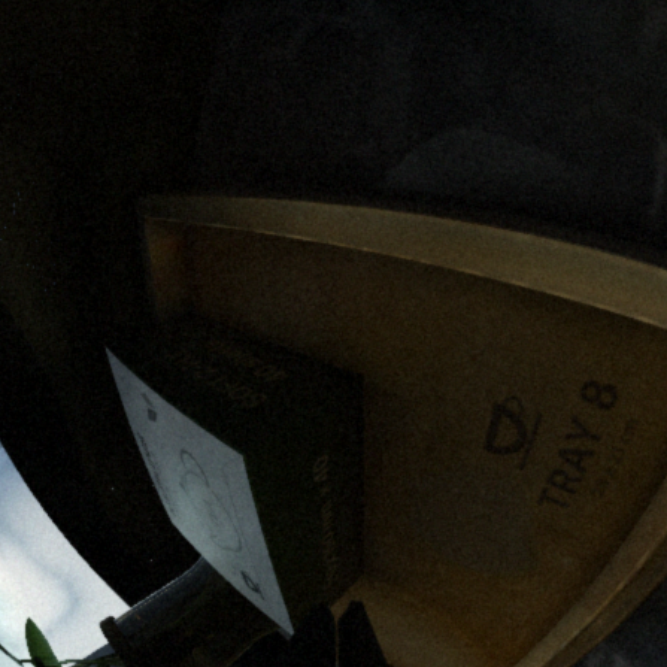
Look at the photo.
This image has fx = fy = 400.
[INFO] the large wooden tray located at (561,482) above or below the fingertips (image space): above
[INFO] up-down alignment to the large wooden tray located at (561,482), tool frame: up by 39 mm
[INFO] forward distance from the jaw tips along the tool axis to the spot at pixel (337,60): 30 mm
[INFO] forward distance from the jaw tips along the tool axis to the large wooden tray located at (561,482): 8 mm
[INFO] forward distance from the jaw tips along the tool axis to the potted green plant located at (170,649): 39 mm
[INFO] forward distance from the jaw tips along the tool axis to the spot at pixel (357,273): 35 mm
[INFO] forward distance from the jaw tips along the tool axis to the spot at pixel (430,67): 14 mm
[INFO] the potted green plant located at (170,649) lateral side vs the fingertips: left
